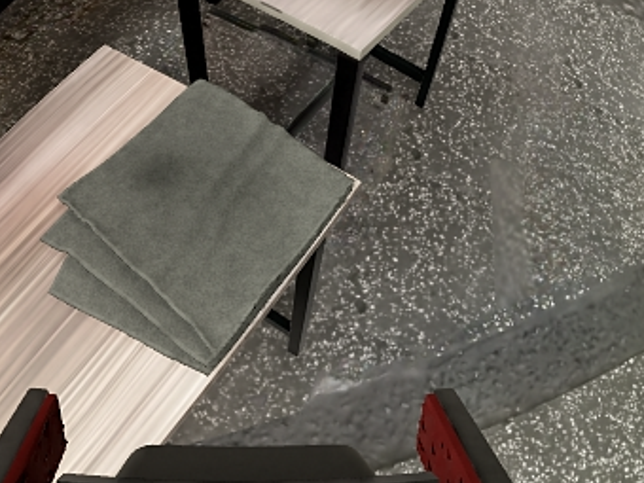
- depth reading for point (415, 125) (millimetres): 1079
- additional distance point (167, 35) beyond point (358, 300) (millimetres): 238
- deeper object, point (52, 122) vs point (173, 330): point (52, 122)
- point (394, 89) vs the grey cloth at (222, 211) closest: grey cloth at (222, 211)
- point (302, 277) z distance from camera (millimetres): 601
